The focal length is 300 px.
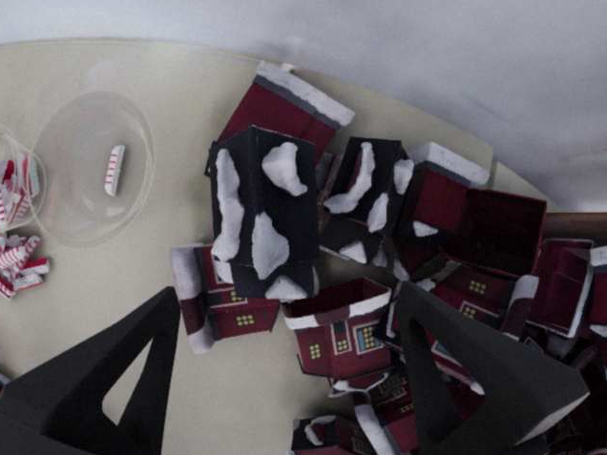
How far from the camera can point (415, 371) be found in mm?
94

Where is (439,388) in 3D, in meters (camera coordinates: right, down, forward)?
(0.049, 0.056, 0.088)

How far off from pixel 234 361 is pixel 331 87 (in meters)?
0.31

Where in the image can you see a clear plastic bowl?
[63, 209]

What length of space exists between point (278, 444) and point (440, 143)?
0.40 metres

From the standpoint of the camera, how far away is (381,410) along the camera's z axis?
24.5 centimetres

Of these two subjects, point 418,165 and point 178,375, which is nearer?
point 418,165

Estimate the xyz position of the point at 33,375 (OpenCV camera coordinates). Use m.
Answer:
(-0.061, 0.034, 0.042)

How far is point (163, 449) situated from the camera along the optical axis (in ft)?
0.90

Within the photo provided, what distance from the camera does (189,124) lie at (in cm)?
27.5

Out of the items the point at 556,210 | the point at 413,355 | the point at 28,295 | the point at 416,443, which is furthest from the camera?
the point at 556,210

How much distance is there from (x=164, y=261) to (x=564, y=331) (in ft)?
1.29

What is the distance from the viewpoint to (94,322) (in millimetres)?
263

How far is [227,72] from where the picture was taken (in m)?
0.28

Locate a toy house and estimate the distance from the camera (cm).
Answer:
(345, 333), 24.4 cm

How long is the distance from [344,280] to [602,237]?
275 millimetres

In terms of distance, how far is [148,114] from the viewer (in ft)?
0.88

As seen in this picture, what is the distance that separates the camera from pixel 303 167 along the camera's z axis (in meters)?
0.15

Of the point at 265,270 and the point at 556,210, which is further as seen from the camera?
the point at 556,210
